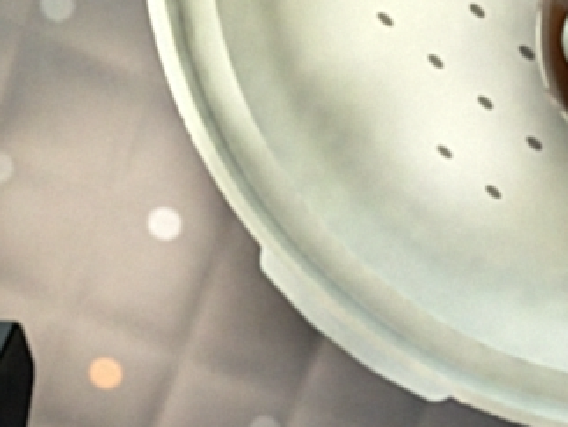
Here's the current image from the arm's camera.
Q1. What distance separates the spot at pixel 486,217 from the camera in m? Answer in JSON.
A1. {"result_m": 0.286}

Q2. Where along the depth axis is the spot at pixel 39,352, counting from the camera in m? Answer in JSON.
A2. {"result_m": 0.304}

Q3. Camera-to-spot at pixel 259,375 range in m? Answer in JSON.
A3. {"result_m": 0.300}

